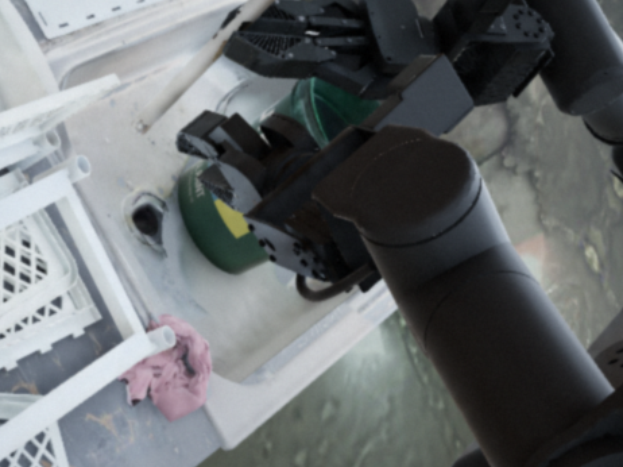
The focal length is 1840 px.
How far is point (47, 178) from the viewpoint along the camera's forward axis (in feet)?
5.26

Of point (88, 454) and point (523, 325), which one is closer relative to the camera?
point (523, 325)

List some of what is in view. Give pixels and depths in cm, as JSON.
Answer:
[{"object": "metallic pole", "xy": [255, 4], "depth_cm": 144.3}, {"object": "white lattice panel", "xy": [60, 258], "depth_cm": 164.4}]

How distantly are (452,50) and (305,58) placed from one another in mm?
131

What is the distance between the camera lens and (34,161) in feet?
5.42

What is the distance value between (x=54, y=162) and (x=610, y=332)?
0.58 metres

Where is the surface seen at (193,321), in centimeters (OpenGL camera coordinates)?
(-13.1, -9.8, -204.0)

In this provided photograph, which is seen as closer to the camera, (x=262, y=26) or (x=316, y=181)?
(x=316, y=181)

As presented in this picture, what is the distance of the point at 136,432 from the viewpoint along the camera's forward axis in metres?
1.64

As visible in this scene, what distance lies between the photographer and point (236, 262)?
6.944 ft

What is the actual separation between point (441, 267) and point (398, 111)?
0.20 metres

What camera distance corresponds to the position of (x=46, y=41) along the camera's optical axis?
5.899 ft

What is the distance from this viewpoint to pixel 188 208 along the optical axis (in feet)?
6.91

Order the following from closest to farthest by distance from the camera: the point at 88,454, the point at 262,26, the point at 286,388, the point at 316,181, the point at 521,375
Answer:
the point at 521,375 → the point at 316,181 → the point at 262,26 → the point at 88,454 → the point at 286,388

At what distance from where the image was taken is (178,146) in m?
1.34

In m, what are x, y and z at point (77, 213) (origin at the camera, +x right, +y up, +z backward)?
(-0.209, 0.017, -1.648)

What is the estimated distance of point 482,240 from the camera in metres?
1.02

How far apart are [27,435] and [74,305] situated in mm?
214
